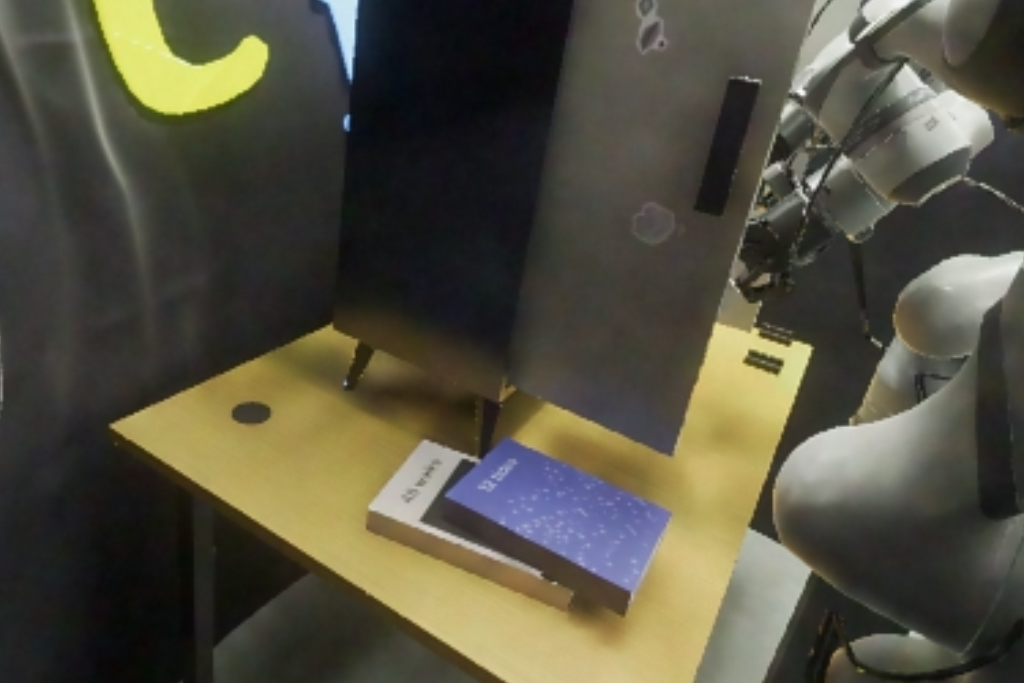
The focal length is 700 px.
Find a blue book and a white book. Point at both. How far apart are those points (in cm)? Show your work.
Blue book: pixel (572, 514), depth ≈ 85.7 cm
White book: pixel (424, 487), depth ≈ 92.8 cm
Gap in the image plane ≈ 18.3 cm
Depth gap = 92.8 − 85.7 = 7.1 cm
Total distance = √(gap in the image plane² + depth gap²) = √(18.3² + 7.1²) = 19.6 cm
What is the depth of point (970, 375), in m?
0.40
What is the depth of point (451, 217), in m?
0.95
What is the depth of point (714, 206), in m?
0.75
